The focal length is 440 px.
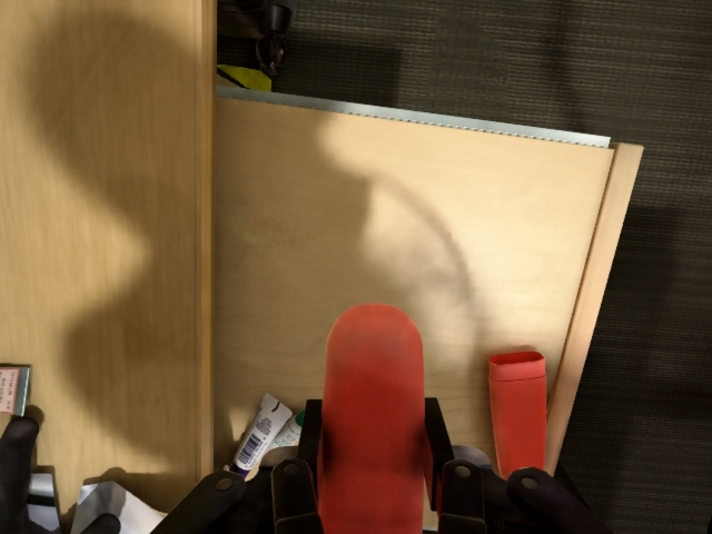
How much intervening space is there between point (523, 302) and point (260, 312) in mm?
204

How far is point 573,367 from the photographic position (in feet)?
1.143

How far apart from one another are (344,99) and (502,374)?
0.773 meters

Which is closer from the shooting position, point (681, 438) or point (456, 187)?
point (456, 187)

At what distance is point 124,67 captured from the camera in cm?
23.2

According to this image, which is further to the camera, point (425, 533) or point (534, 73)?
point (425, 533)

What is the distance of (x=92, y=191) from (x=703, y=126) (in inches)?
46.55

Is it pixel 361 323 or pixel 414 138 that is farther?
pixel 414 138

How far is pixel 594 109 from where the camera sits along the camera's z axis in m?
0.952

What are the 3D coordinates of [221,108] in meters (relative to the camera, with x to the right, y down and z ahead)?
(-0.094, -0.111, 0.307)

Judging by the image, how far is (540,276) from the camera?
33.4cm

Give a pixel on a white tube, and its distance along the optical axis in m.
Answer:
(260, 439), 0.354 m

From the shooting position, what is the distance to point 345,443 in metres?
0.158

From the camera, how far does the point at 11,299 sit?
0.264 m

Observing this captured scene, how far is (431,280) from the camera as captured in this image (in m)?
0.336

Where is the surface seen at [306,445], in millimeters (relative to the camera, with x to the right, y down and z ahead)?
(-17, 60, 147)

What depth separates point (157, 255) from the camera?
10.11 inches

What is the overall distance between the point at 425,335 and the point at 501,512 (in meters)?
0.222
